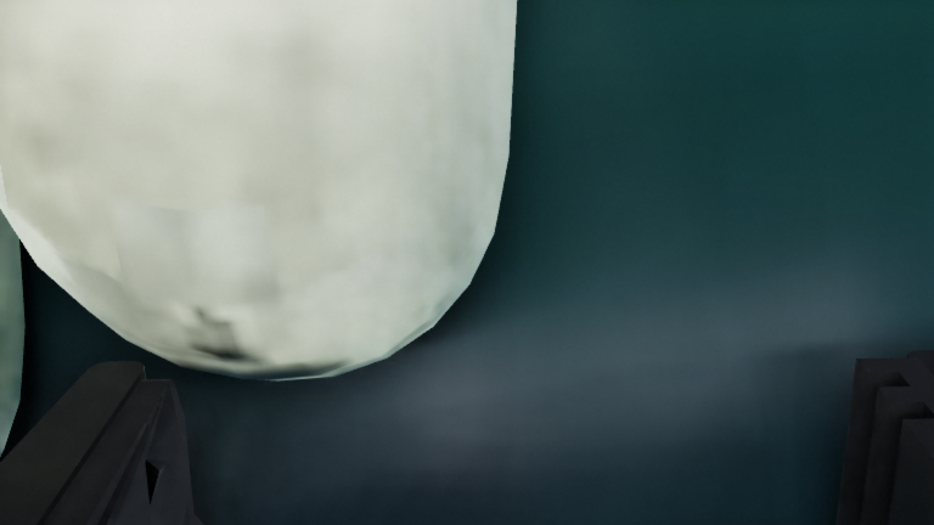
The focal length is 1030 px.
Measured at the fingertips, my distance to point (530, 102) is 0.031 meters.
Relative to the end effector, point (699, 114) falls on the right.
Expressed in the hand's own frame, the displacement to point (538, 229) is 0.002 meters to the right, 0.011 meters up and 0.018 meters forward.
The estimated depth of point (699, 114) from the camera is 0.085 meters.
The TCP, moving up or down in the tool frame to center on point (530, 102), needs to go 0.020 meters up.
